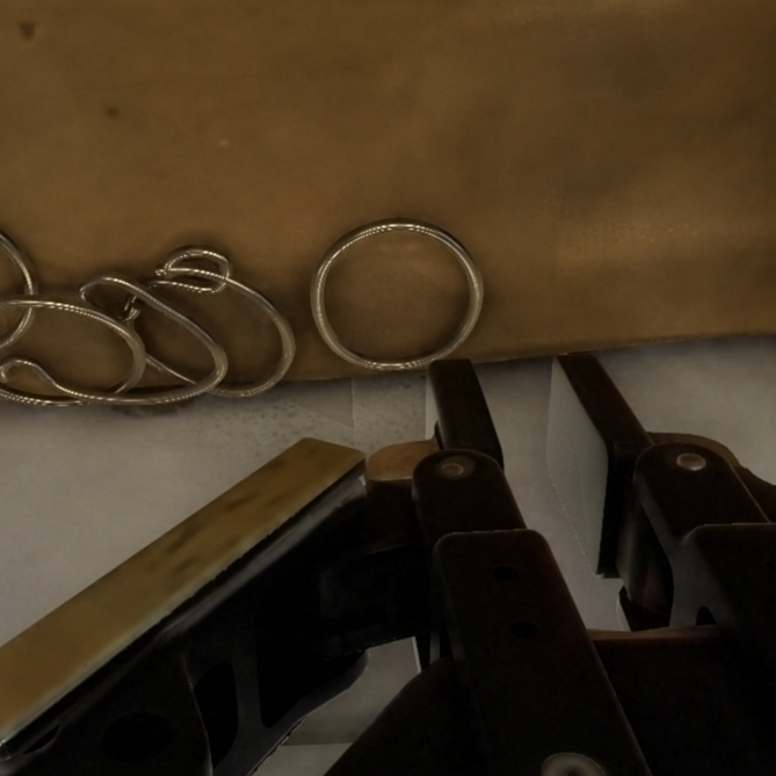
- Edge to edge, how wide is the metal ring at pixel x=419, y=226, in centimetres? Use a full sentence.
- Side to side, the width of the metal ring at pixel x=419, y=226 is about 3 cm.
